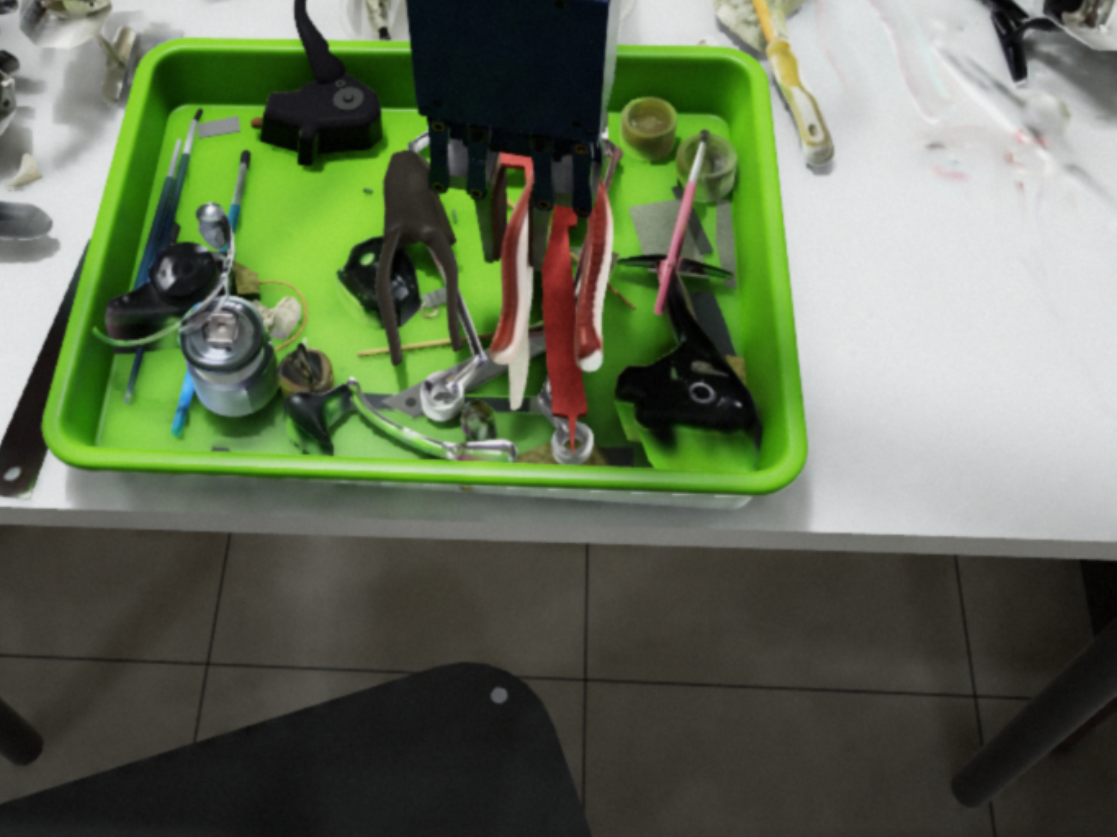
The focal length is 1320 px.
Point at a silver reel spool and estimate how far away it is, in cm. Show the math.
Position in the image: (231, 339)
Endpoints: (188, 371), (272, 341)
Span in the image = √((272 - 188)² + (371 - 341)²) = 89 px
Real span ≈ 4.6 cm
Distance = focal length · real span / span in the image = 1320 · 4.6 / 89 = 68.2 cm
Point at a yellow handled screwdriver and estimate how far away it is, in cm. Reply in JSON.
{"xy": [789, 82], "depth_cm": 78.8}
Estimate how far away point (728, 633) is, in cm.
139.8
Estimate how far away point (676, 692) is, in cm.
136.6
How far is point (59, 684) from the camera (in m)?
1.392
